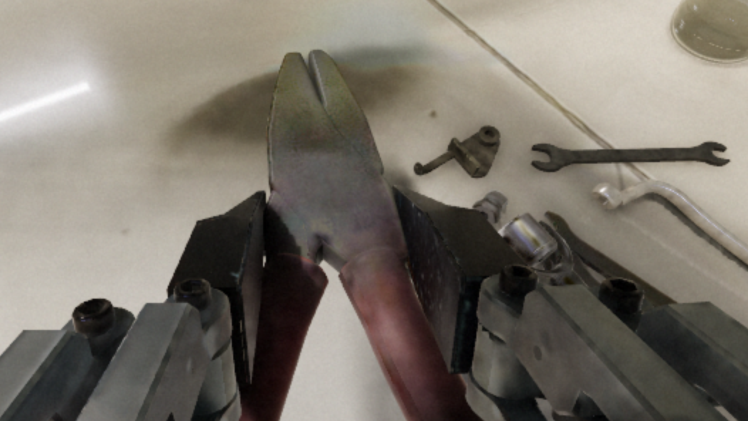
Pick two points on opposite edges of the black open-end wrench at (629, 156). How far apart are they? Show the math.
True size ≈ 10.0 cm
Endpoints: (549, 157), (715, 155)
Size in the image = √((715 - 549)² + (157 - 155)²) = 166 px
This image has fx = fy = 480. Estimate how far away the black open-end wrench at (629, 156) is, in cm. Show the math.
Depth = focal length · true size / size in the image = 480 · 10.0 / 166 = 28.9 cm
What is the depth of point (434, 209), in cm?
10.2
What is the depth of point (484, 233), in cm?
9.1
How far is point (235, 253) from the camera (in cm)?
8.6
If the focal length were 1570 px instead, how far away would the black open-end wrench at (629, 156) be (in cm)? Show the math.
Depth = focal length · true size / size in the image = 1570 · 10.0 / 166 = 94.6 cm
